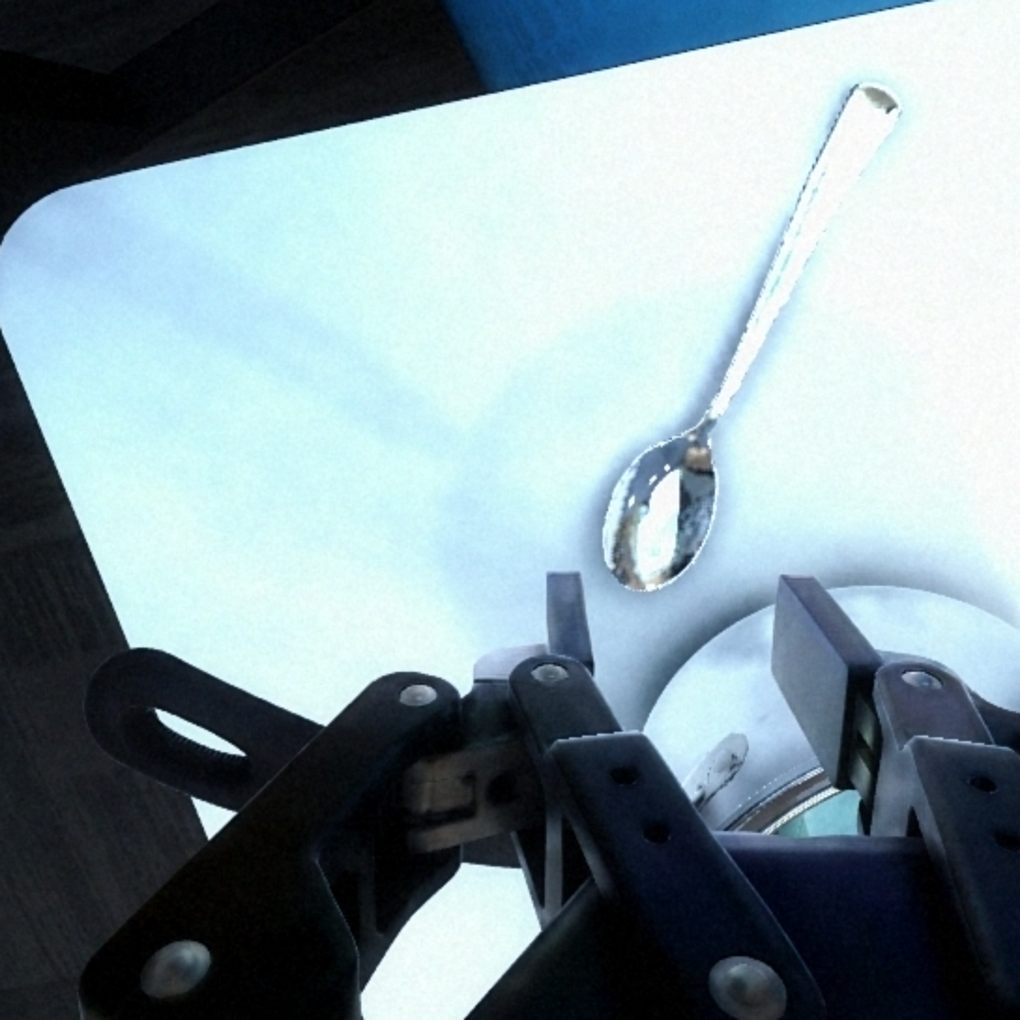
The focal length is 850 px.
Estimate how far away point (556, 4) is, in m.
0.412
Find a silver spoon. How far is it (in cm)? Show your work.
Position in the image: (672, 528)
Edges: (627, 587), (857, 84)
Size in the image = sqrt((857 - 627)**2 + (587 - 84)**2) = 553 px
Actual size ~ 17.1 cm
Distance from the camera = focal length * actual size / size in the image = 850 * 17.1 / 553 = 26.3 cm
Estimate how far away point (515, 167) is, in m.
0.263
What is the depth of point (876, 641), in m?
0.252
